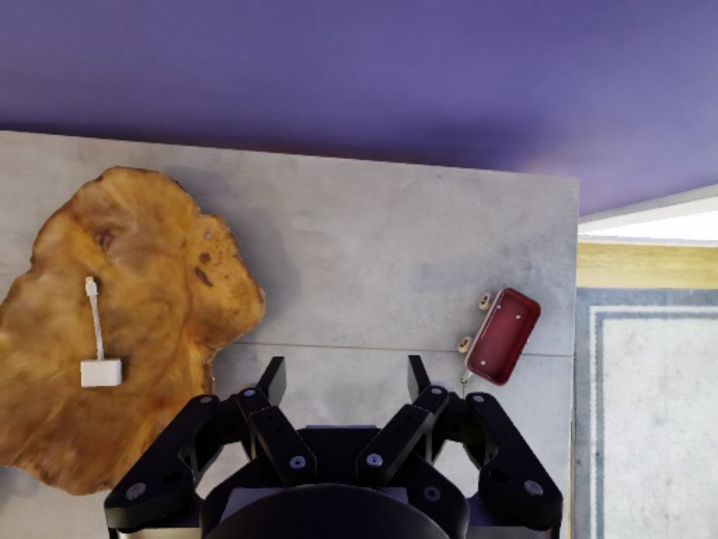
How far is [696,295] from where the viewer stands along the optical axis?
1.22 metres

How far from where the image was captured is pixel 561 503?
96mm

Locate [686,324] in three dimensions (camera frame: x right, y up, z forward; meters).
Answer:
(1.237, -0.209, 1.210)

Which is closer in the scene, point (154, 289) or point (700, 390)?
point (154, 289)

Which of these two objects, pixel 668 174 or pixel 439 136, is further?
pixel 668 174

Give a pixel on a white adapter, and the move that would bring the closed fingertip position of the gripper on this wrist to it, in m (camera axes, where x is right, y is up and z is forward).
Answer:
[93, 372], offset (-0.269, -0.046, 0.125)

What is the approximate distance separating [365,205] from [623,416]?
1.40m

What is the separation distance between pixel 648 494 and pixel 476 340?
4.816 feet

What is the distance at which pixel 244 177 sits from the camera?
371mm

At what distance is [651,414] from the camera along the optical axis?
119.2 cm

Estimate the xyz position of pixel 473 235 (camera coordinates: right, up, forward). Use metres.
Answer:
(0.139, 0.042, 0.388)

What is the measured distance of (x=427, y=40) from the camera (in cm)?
22.6

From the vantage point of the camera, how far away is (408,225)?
0.38 metres

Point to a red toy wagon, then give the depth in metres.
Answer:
(483, 353), 0.359 metres

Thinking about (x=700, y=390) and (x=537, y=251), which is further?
(x=700, y=390)

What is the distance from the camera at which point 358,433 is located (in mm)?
128

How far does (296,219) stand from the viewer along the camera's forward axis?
1.227 ft

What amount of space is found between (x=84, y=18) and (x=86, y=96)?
0.13 metres

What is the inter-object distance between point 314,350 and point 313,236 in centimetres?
13.2
